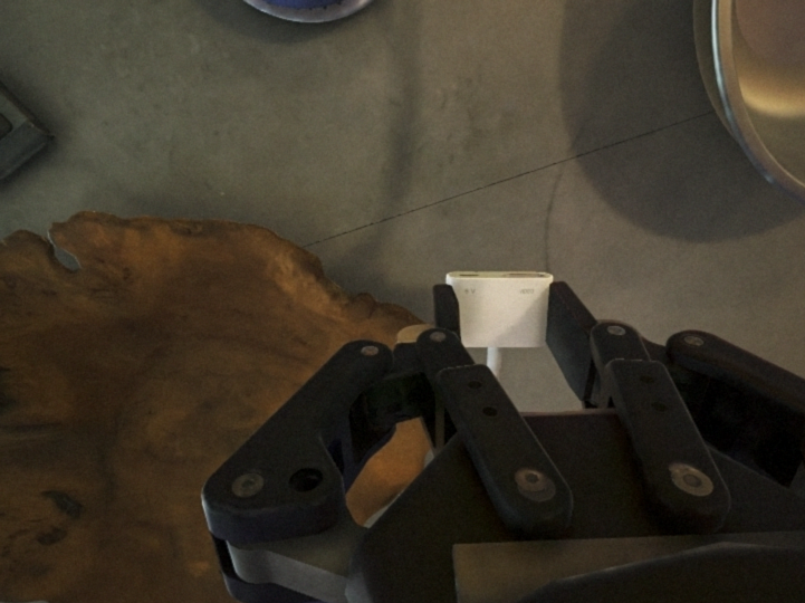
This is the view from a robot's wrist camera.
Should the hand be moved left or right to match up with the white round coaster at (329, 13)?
Should be left.
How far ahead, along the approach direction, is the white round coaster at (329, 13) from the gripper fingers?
Roughly 8.7 centimeters ahead of the tips.
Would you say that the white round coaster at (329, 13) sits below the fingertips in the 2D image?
No.
